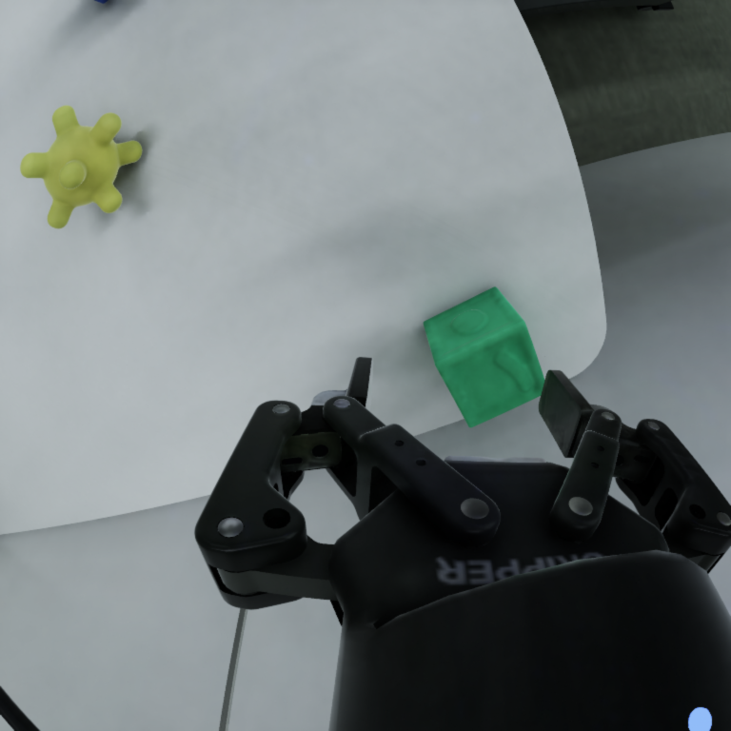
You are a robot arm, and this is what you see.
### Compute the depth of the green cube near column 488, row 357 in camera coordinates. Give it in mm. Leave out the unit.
197

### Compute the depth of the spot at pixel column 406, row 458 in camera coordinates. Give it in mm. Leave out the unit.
86

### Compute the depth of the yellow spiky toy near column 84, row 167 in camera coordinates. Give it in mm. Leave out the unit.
135

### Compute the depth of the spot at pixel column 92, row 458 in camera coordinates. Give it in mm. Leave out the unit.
327

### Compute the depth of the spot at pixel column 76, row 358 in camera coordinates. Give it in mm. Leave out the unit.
260

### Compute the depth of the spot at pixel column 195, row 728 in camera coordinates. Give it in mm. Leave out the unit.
144

